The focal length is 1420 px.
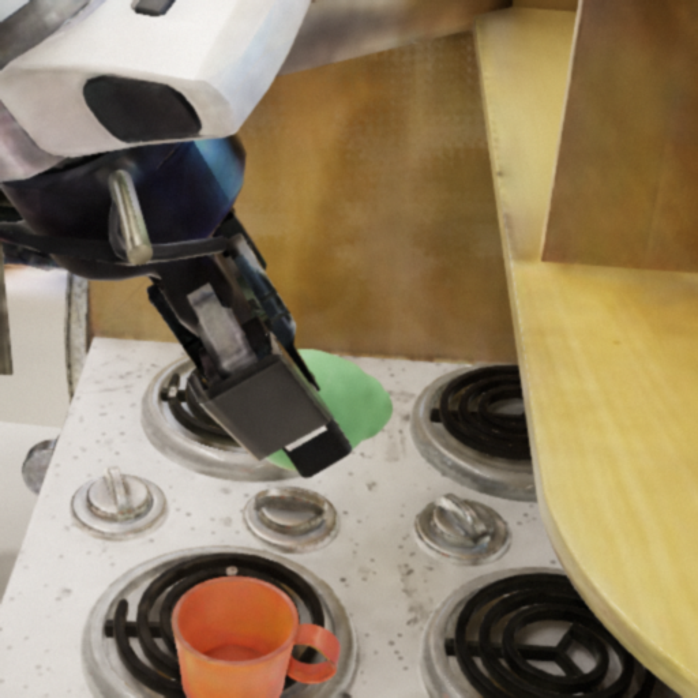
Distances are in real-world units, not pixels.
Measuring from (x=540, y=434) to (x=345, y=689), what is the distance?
281mm

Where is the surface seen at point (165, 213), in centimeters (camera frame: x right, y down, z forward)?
(-5.7, -4.2, 43.9)

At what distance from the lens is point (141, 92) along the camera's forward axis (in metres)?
0.379

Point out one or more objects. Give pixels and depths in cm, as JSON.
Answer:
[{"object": "stove knob", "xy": [120, 492], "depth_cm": 77.0}, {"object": "orange-red cup", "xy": [231, 659], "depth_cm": 66.4}]

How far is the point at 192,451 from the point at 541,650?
0.240 metres

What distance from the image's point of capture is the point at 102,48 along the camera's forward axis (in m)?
0.381

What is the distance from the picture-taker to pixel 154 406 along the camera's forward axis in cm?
85.3

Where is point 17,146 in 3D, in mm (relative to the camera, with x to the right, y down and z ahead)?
(-95, -58, 407)

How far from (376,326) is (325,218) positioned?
8.5 cm

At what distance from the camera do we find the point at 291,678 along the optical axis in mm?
663

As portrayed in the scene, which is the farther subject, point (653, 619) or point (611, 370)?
point (611, 370)

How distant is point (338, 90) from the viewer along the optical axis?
844 mm

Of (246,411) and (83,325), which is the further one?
(83,325)

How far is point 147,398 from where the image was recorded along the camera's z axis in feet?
2.824

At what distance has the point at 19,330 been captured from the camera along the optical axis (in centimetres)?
199.5

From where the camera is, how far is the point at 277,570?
28.59 inches

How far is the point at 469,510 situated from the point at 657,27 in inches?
13.66

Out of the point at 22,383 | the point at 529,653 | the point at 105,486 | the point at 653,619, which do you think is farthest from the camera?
the point at 22,383
